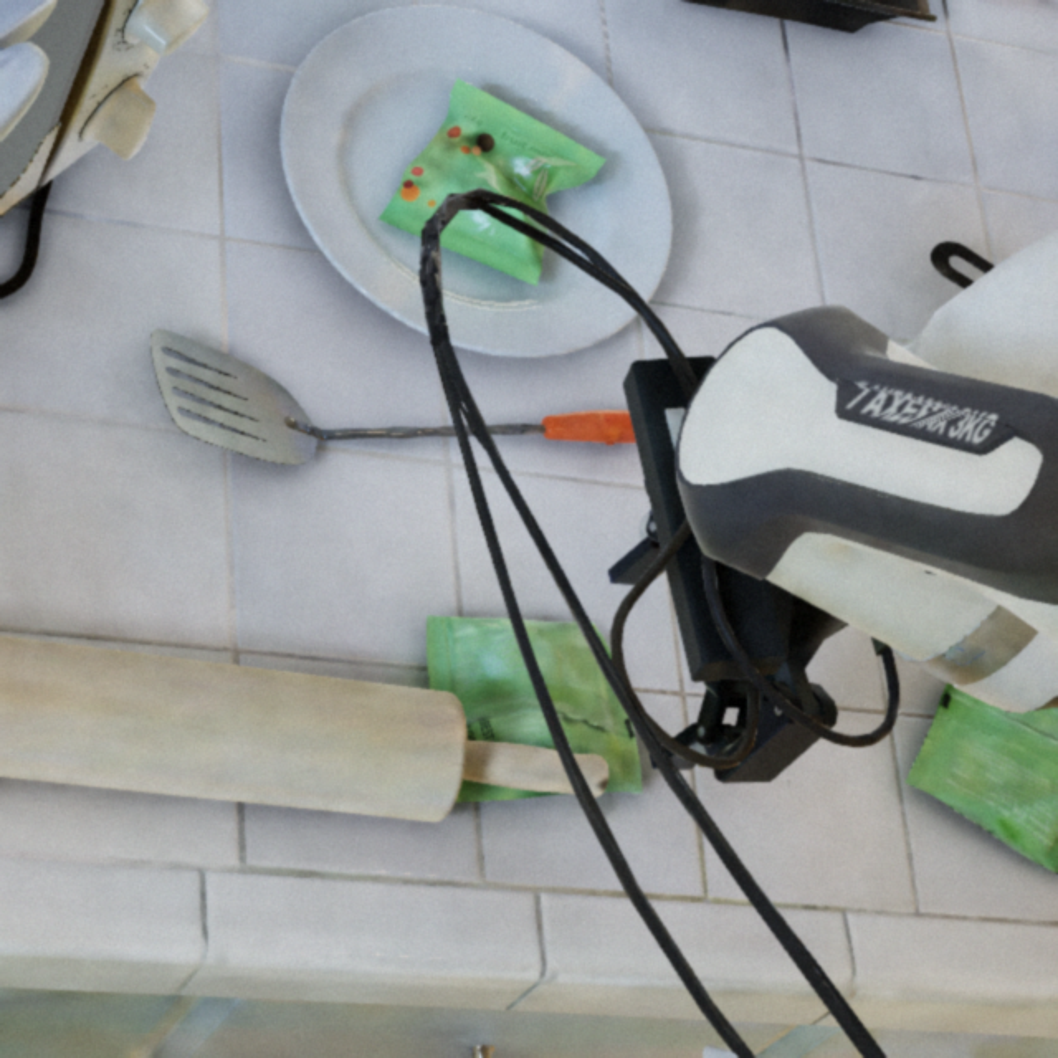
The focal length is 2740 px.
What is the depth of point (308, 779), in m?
1.17
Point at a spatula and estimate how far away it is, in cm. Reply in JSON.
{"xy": [280, 424], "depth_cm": 128.4}
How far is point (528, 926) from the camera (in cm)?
122.4
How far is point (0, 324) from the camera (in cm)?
126.6
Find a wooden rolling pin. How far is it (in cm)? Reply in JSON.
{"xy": [397, 774], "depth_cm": 117.8}
